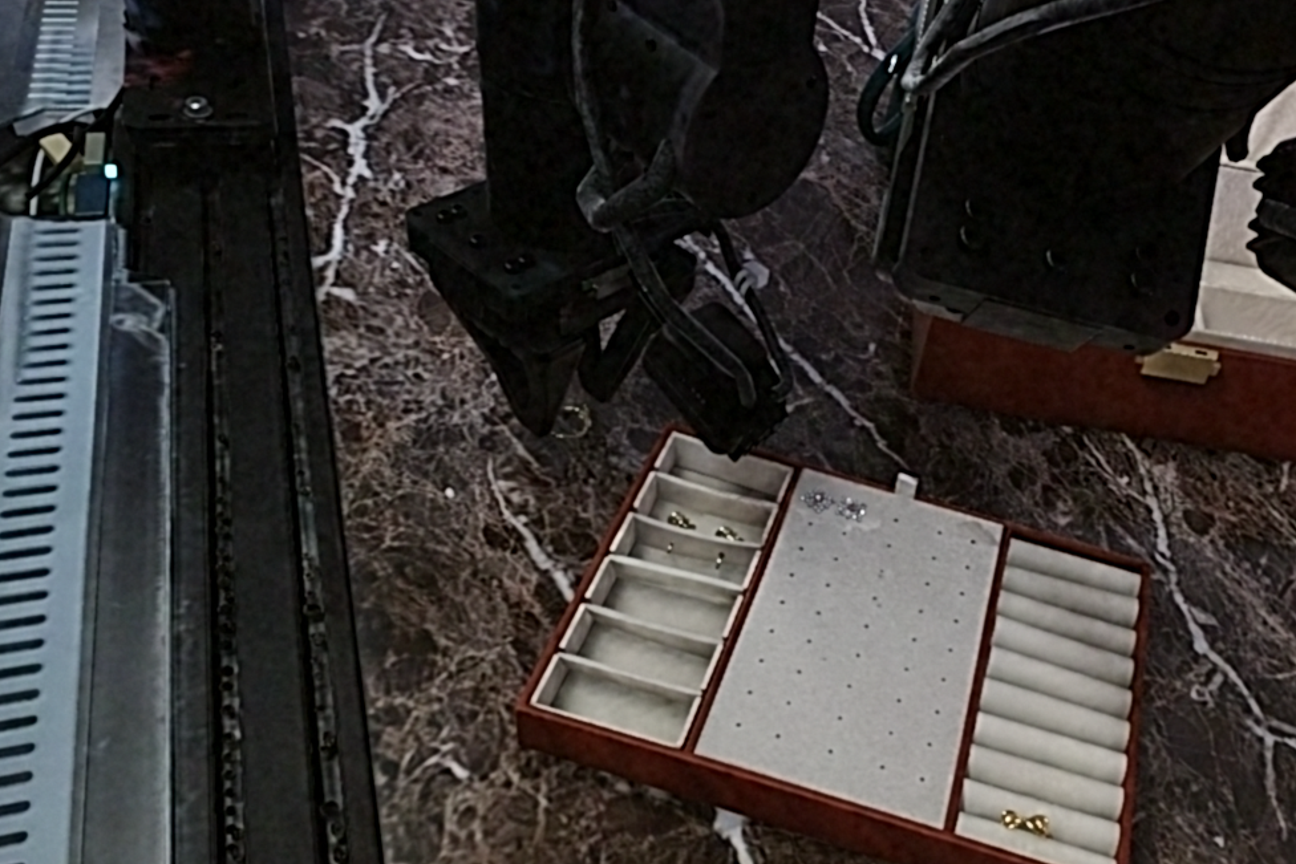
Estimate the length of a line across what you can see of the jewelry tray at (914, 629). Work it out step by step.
True size ≈ 21.5 cm
Opposite edges: (587, 570), (1137, 744)
Apparent size = √((1137 - 587)² + (744 - 570)²) = 577 px
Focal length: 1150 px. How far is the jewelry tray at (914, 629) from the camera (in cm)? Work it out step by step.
Depth = focal length · true size / apparent size = 1150 · 21.5 / 577 = 42.9 cm
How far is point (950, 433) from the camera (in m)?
0.555
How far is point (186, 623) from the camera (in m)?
0.419
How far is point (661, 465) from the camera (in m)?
0.482
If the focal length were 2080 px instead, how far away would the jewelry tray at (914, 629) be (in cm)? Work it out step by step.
Depth = focal length · true size / apparent size = 2080 · 21.5 / 577 = 77.5 cm
